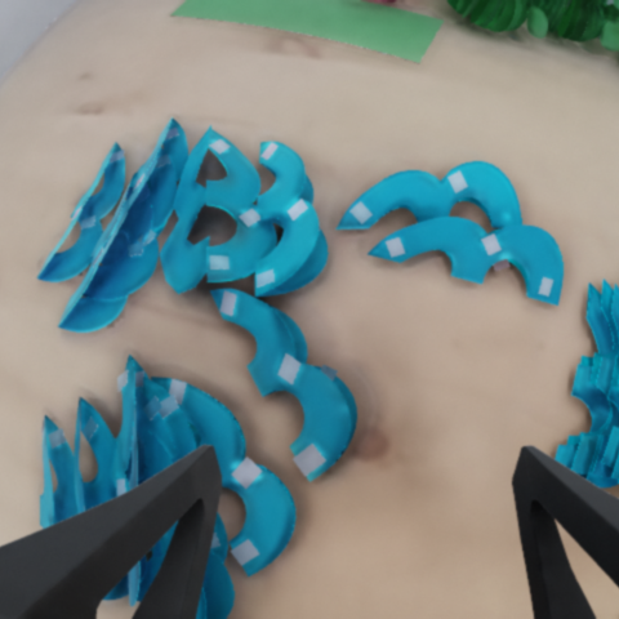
(1) How far is point (615, 75) laterally from where the fingertips are?
Solution: Right 20.7 cm
(2) Vertically, in the tool's frame, how far is it from the tool tip's line to point (615, 75)?
Solution: Up 15.1 cm
(3) Which is nearer the gripper: point (147, 379), or point (431, 453)?
Solution: Point (431, 453)
(4) Is the gripper going to be short of point (615, 75) even after moving 50 cm in the direction it points? Write 1 for yes and 0 for no.
Solution: 0
